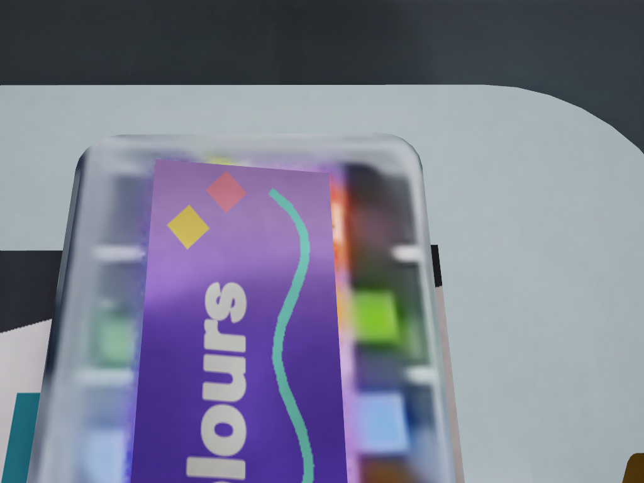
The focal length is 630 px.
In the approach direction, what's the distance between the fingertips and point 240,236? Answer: 4.9 cm
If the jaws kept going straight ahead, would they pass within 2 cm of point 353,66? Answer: nope
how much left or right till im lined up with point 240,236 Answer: left by 1.4 cm
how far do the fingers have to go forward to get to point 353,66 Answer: 16.4 cm
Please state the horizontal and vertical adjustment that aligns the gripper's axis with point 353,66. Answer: right by 1.6 cm, up by 3.0 cm
